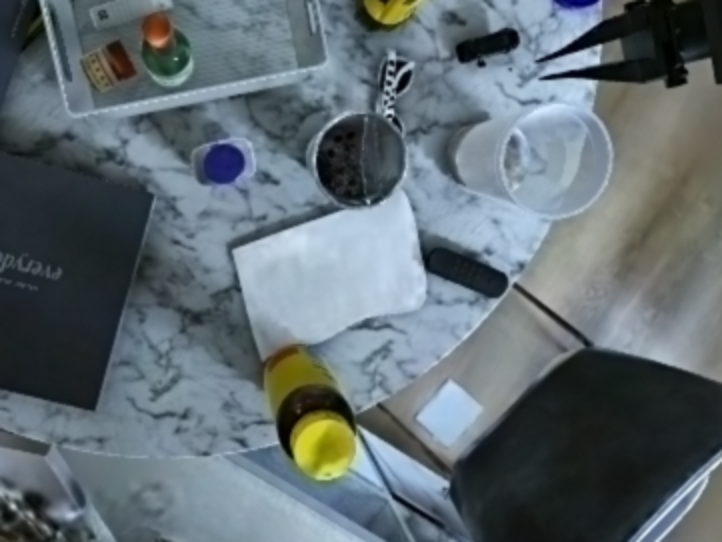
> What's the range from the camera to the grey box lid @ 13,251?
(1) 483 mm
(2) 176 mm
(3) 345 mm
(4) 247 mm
1
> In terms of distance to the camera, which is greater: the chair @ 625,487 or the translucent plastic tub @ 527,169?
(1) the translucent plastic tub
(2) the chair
2
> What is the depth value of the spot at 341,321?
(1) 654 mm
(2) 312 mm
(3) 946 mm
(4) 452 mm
1
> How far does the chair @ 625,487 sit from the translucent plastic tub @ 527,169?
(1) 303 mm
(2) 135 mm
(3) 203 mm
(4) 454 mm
4
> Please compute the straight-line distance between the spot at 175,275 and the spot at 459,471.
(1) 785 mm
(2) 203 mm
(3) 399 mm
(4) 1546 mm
1
